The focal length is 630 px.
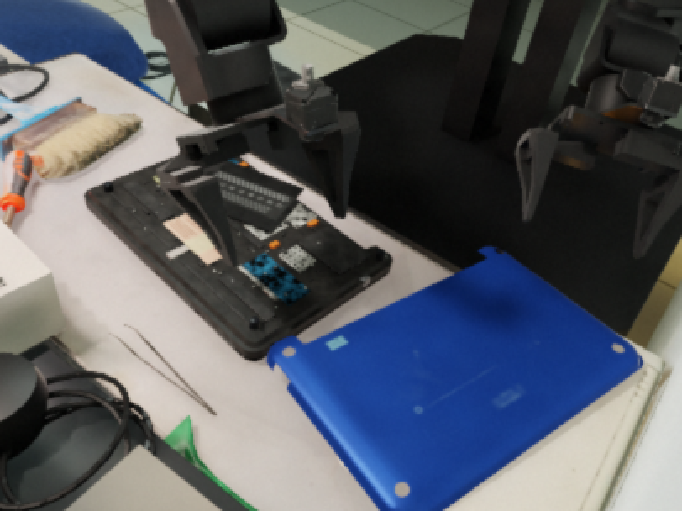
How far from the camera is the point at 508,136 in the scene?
0.896m

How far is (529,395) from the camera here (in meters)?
0.469

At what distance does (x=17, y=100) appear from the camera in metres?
0.743

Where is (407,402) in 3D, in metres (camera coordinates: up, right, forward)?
(-0.107, 0.049, 0.460)

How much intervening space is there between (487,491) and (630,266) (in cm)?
46.2

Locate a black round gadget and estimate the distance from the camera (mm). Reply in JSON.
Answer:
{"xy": [4, 409], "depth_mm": 368}

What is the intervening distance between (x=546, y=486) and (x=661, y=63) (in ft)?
1.229

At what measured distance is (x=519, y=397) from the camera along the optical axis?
468 mm

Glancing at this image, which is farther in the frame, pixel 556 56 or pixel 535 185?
pixel 556 56

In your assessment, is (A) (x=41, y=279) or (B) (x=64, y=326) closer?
(A) (x=41, y=279)

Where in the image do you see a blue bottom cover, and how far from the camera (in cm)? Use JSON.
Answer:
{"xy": [447, 379], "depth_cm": 47.9}

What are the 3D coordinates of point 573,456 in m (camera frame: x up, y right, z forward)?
(-0.145, 0.168, 0.450)

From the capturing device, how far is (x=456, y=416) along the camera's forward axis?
1.484ft

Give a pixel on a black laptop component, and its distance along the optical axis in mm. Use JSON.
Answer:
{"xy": [242, 199], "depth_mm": 637}

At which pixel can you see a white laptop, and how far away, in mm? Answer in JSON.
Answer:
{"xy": [580, 479], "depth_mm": 437}

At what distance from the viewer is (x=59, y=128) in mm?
693

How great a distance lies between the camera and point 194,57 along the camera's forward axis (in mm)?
419

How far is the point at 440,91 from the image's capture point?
3.473ft

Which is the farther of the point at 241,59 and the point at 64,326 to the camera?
the point at 64,326

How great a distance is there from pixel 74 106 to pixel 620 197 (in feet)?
2.400

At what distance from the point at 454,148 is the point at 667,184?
16.62 inches
